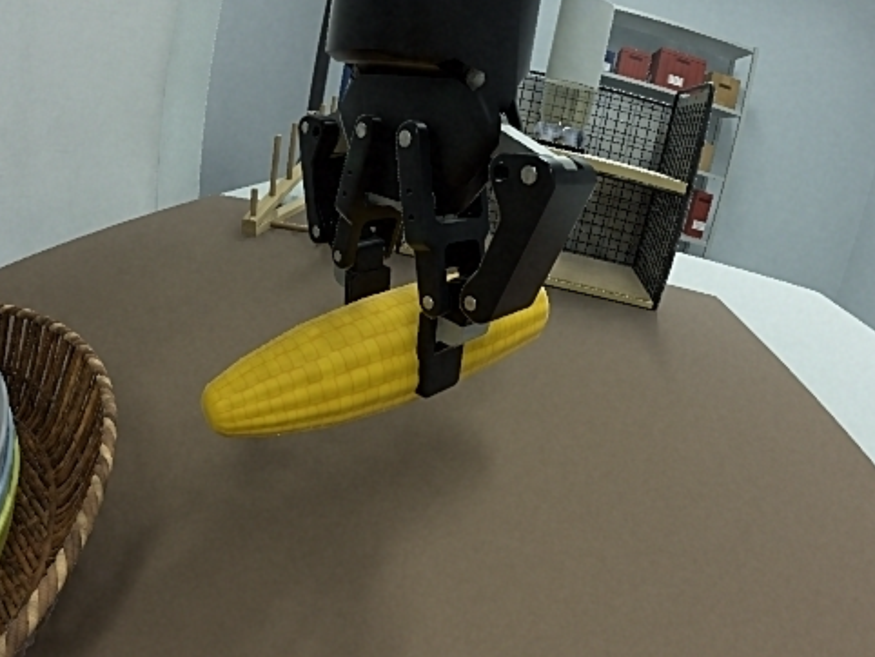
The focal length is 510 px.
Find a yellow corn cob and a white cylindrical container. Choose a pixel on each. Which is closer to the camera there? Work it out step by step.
Yellow corn cob: at (380, 374), depth ≈ 18.1 cm
White cylindrical container: at (578, 91), depth ≈ 53.1 cm
Compare the depths: 18.1 < 53.1
Answer: yellow corn cob
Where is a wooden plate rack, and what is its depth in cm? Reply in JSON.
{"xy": [260, 216], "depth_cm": 53.7}
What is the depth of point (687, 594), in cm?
18.8
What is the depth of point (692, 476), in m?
0.28
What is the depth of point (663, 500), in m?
0.25
